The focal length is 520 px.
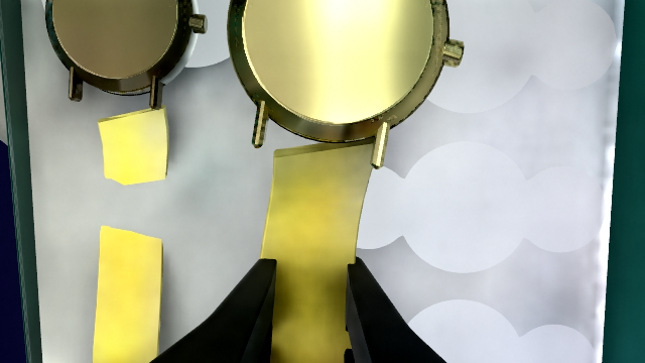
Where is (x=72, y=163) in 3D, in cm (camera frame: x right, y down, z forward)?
(-6.9, -0.5, 14.4)

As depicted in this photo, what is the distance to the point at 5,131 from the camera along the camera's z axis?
0.698 metres

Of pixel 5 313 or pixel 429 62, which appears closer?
pixel 429 62

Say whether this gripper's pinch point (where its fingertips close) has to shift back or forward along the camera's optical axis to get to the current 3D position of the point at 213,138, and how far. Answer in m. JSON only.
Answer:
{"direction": "forward", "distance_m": 0.029}

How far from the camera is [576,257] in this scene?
147mm

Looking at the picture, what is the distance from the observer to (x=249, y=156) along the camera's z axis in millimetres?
146

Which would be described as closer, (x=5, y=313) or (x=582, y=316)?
(x=582, y=316)

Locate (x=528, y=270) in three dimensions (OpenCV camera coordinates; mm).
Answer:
(58, 25, 148)

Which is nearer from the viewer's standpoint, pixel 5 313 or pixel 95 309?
pixel 95 309

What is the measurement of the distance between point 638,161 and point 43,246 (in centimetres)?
17.0

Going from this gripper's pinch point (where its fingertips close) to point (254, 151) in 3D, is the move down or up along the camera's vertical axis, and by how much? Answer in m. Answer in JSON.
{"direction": "up", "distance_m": 0.029}

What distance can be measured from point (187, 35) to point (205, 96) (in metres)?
0.020

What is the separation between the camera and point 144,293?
145 mm

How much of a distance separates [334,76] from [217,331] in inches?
1.76

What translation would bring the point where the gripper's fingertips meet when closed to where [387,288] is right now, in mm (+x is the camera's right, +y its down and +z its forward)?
(21, 10, 34)

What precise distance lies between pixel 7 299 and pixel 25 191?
36.37 inches

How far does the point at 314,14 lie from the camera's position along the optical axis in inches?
3.43

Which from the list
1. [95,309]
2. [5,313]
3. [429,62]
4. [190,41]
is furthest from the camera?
[5,313]

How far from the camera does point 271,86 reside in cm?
8.8

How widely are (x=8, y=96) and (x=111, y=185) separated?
3.9cm

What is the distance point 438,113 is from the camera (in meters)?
0.144

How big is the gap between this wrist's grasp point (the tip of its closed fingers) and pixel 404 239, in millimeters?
41

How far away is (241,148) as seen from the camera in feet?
0.477

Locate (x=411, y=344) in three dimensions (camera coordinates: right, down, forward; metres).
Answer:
(0.013, 0.023, 0.074)

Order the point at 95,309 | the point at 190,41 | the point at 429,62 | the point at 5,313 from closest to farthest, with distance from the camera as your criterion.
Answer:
the point at 429,62
the point at 190,41
the point at 95,309
the point at 5,313

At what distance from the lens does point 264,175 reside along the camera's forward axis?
146 millimetres

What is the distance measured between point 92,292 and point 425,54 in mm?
116
